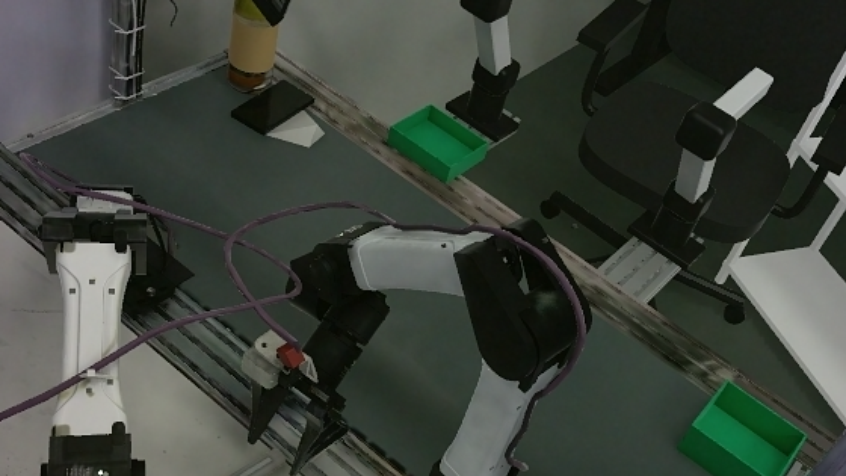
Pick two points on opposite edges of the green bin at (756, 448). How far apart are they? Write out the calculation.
Actual span ~ 14.4 cm
Edges: (701, 412), (784, 473)
Apparent span = sqrt((784 - 701)**2 + (473 - 412)**2) = 103 px
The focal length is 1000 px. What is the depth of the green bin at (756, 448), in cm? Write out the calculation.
Depth = focal length * actual span / apparent span = 1000 * 14.4 / 103 = 139.8 cm
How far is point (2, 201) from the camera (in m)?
1.384
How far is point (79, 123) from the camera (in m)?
1.535
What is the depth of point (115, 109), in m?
1.579
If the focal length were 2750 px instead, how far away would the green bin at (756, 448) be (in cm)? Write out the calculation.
Depth = focal length * actual span / apparent span = 2750 * 14.4 / 103 = 384.5 cm
